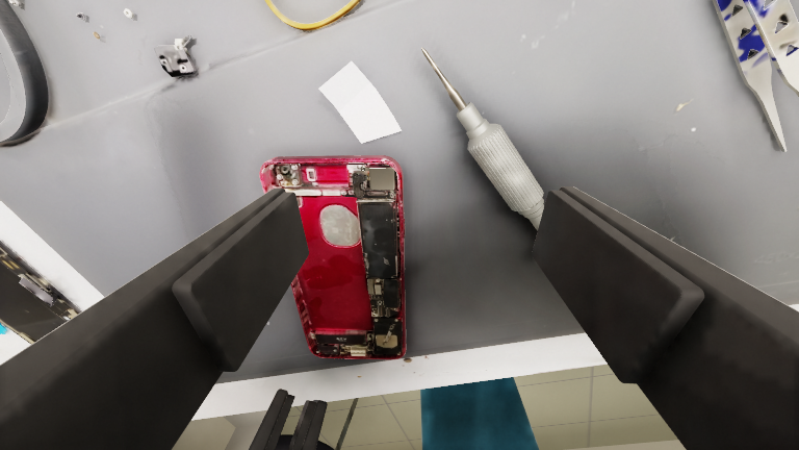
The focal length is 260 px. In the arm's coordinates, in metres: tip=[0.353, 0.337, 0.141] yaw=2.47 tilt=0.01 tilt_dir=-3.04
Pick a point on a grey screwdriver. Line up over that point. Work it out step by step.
Grey screwdriver: at (495, 156)
Spot straight below the gripper: (415, 176)
Error right in the picture ≈ 0.031 m
Error up in the picture ≈ 0.012 m
Picture right, in the arm's axes = (cos(yaw), sin(yaw)) = (cos(2.47), sin(2.47)) = (-0.783, 0.622)
Picture up, in the arm's axes = (-sin(yaw), cos(yaw)) = (-0.622, -0.783)
Move = error right * picture right + error up * picture up = 0.031 * (-0.783, 0.622) + 0.012 * (-0.622, -0.783) = (-0.032, 0.010) m
Target = tip + move = (0.353, 0.337) + (-0.032, 0.010) = (0.321, 0.347) m
Distance to move = sqrt((-0.032)^2 + 0.010^2) = 0.034 m
Lined up already (within 0.02 m)? 0.034 >= 0.02, so no
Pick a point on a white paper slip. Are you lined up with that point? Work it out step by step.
White paper slip: at (370, 111)
Spot straight below the gripper: (415, 176)
Error right in the picture ≈ -0.019 m
Error up in the picture ≈ 0.028 m
Picture right, in the arm's axes = (cos(yaw), sin(yaw)) = (cos(2.47), sin(2.47)) = (-0.783, 0.622)
Picture up, in the arm's axes = (-sin(yaw), cos(yaw)) = (-0.622, -0.783)
Move = error right * picture right + error up * picture up = -0.019 * (-0.783, 0.622) + 0.028 * (-0.622, -0.783) = (-0.003, -0.034) m
Target = tip + move = (0.353, 0.337) + (-0.003, -0.034) = (0.350, 0.303) m
Distance to move = sqrt((-0.003)^2 + (-0.034)^2) = 0.034 m
Lined up (within 0.02 m)? 0.034 >= 0.02, so no
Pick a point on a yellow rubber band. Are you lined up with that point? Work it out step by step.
Yellow rubber band: at (271, 3)
Spot straight below the gripper: (415, 176)
Error right in the picture ≈ -0.052 m
Error up in the picture ≈ 0.065 m
Picture right, in the arm's axes = (cos(yaw), sin(yaw)) = (cos(2.47), sin(2.47)) = (-0.783, 0.622)
Picture up, in the arm's axes = (-sin(yaw), cos(yaw)) = (-0.622, -0.783)
Move = error right * picture right + error up * picture up = -0.052 * (-0.783, 0.622) + 0.065 * (-0.622, -0.783) = (0.000, -0.083) m
Target = tip + move = (0.353, 0.337) + (0.000, -0.083) = (0.353, 0.254) m
Distance to move = sqrt(0.000^2 + (-0.083)^2) = 0.083 m
Lined up (within 0.02 m)? 0.083 >= 0.02, so no
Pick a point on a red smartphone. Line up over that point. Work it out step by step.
Red smartphone: at (339, 316)
Spot straight below the gripper: (415, 176)
Error right in the picture ≈ -0.048 m
Error up in the picture ≈ -0.092 m
Picture right, in the arm's axes = (cos(yaw), sin(yaw)) = (cos(2.47), sin(2.47)) = (-0.783, 0.622)
Picture up, in the arm's axes = (-sin(yaw), cos(yaw)) = (-0.622, -0.783)
Move = error right * picture right + error up * picture up = -0.048 * (-0.783, 0.622) + (-0.092) * (-0.622, -0.783) = (0.095, 0.042) m
Target = tip + move = (0.353, 0.337) + (0.095, 0.042) = (0.448, 0.379) m
Distance to move = sqrt(0.095^2 + 0.042^2) = 0.104 m
Lined up already (within 0.02 m)? 0.104 >= 0.02, so no
